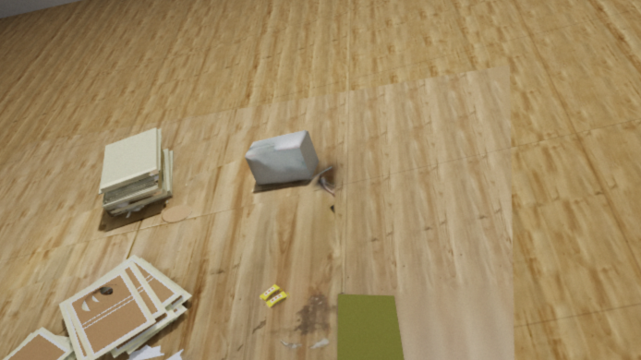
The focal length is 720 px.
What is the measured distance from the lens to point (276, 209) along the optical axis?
6.367 feet

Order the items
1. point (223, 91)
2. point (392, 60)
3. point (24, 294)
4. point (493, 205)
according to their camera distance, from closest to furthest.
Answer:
point (493, 205)
point (24, 294)
point (392, 60)
point (223, 91)

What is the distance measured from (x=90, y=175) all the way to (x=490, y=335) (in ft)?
5.028

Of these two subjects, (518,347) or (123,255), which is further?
(123,255)

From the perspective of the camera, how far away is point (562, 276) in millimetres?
1441

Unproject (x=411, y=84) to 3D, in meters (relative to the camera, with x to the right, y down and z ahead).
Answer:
(0.288, -0.302, 2.280)

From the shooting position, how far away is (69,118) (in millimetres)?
2861

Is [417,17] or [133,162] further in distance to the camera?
[417,17]

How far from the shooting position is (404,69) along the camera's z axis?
2377mm

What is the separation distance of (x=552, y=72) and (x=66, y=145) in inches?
67.07

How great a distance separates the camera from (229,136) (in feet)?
7.733

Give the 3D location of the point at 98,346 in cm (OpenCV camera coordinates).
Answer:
(-49.4, 37.2, 163.3)

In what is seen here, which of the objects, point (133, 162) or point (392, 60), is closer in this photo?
point (133, 162)

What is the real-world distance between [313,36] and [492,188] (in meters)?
1.308

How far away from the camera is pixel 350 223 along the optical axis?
5.879ft

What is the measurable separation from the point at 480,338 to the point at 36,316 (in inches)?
45.04

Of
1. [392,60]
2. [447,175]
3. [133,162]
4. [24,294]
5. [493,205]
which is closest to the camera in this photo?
[493,205]

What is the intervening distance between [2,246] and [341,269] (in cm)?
113.5

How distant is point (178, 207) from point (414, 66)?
2.929 ft

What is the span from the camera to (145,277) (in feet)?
5.916

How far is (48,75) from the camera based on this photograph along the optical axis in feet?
10.965

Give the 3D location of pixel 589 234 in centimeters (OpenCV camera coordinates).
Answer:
(57.5, 11.7, 151.2)

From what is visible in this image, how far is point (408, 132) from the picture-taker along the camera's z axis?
80.93 inches
